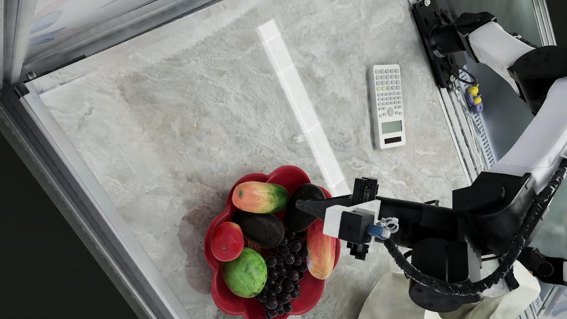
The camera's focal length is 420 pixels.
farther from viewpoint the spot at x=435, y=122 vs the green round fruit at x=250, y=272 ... spot at x=435, y=122
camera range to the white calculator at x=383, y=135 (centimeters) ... 83.8
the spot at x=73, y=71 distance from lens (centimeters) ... 54.1
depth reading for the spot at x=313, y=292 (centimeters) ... 70.9
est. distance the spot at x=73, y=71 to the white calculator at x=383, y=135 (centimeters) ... 55.8
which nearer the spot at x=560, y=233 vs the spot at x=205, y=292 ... spot at x=205, y=292
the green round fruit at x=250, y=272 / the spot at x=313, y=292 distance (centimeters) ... 15.6
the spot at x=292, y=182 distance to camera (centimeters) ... 69.5
